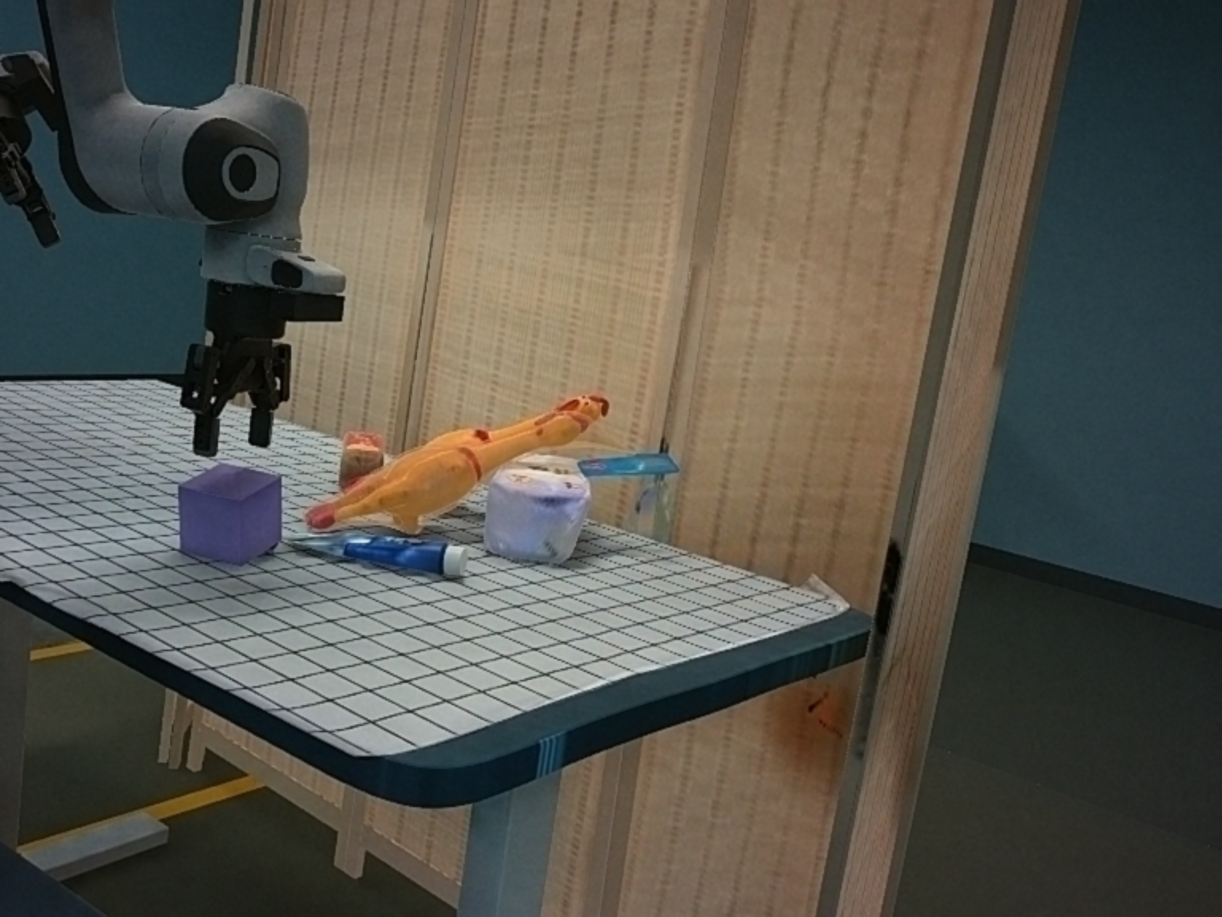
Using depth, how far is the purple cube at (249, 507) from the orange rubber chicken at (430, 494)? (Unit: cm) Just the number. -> 24
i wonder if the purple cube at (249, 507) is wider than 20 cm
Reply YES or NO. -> NO
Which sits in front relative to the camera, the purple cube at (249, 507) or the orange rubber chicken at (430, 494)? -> purple cube
